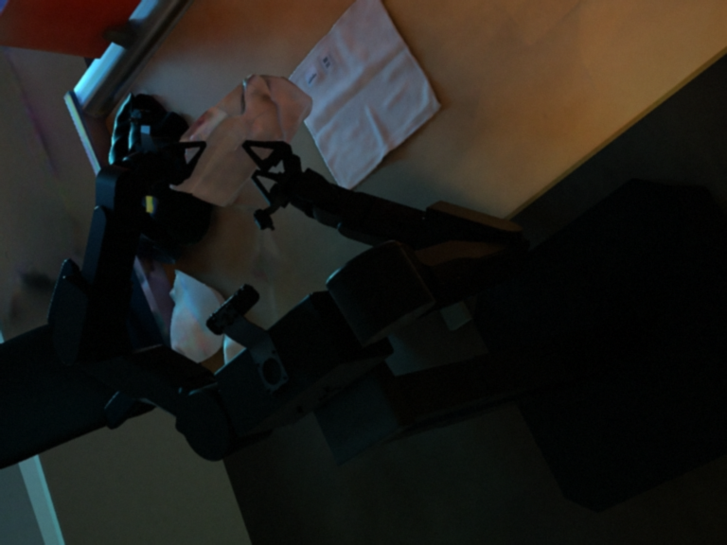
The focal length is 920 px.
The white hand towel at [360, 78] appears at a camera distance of 1.86 meters.
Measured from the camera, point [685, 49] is 1.43 meters away.
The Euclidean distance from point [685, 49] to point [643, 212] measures 0.63 meters.
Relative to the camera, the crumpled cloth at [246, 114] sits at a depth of 1.73 meters.
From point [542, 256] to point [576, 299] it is 0.13 meters.
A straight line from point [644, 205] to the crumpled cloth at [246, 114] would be 0.89 meters long.
